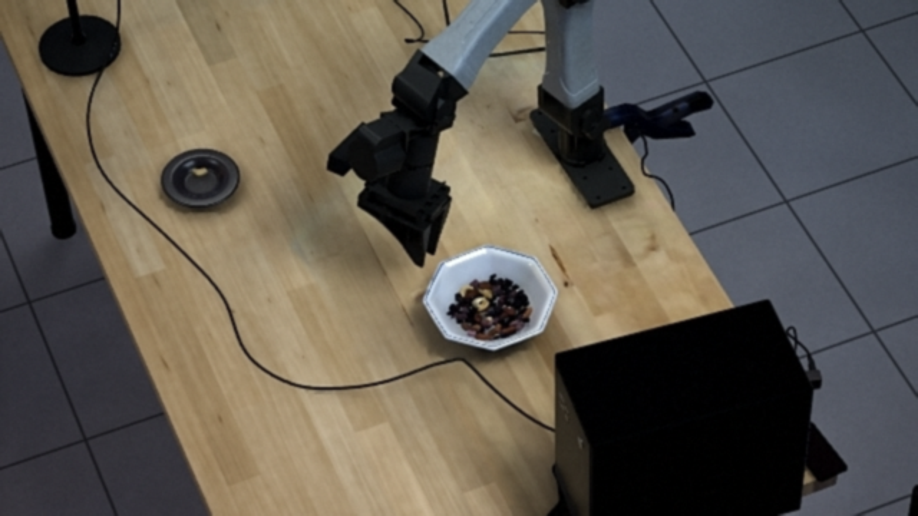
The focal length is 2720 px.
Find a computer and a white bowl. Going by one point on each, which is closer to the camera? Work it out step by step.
Computer: pixel (616, 424), depth ≈ 317.4 cm
White bowl: pixel (442, 287), depth ≈ 359.8 cm
Comparison: 317.4 < 359.8
Answer: computer
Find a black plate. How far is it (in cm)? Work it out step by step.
Location: (208, 184)
Edge pixels: (160, 178), (239, 178)
Span in pixels = 239 − 160 = 79 px
Real span ≈ 11.0 cm
Distance from the camera = focal length × real span / span in pixels = 2720 × 11.0 / 79 = 378.7 cm
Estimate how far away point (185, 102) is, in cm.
388.9
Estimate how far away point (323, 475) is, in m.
3.451
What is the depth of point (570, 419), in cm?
324.3
